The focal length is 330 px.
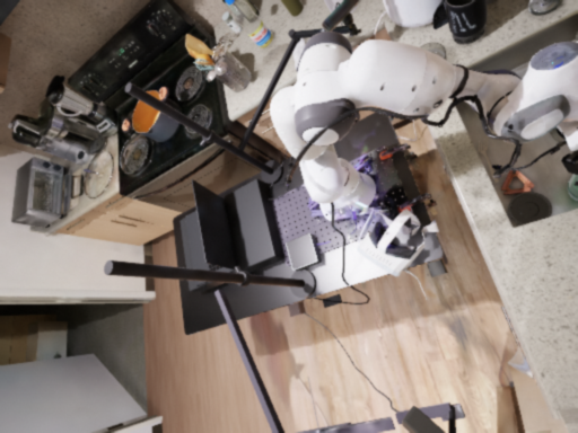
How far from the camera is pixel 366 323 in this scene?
188.9 centimetres

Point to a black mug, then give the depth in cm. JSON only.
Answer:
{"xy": [470, 31], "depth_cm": 100.2}

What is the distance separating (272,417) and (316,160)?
655 millimetres

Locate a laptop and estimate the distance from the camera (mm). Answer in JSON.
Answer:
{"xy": [215, 252], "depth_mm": 1261}

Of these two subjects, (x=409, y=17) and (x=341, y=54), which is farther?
(x=409, y=17)

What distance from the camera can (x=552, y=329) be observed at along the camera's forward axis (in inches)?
32.05

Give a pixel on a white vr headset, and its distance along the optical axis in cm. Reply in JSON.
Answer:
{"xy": [391, 255], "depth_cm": 108.9}

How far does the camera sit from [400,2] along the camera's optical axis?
3.521 ft

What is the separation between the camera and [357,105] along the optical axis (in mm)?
598

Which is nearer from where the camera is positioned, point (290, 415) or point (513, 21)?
point (513, 21)

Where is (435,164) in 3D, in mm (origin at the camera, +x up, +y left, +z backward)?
(295, -823, -1879)

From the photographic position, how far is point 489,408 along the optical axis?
1.525 m

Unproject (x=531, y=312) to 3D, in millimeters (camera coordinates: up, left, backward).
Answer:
(-243, -611, -842)

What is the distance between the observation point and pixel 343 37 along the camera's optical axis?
2.052ft

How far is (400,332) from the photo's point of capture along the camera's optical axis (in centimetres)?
178.8

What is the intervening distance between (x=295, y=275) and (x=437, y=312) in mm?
876

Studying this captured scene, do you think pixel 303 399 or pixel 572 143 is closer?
pixel 572 143

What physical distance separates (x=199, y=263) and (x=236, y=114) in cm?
70.6

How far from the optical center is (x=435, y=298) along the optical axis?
68.33 inches

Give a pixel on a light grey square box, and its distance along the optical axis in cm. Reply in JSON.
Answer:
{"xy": [307, 252], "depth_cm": 128.1}

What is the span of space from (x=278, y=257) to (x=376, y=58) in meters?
0.927
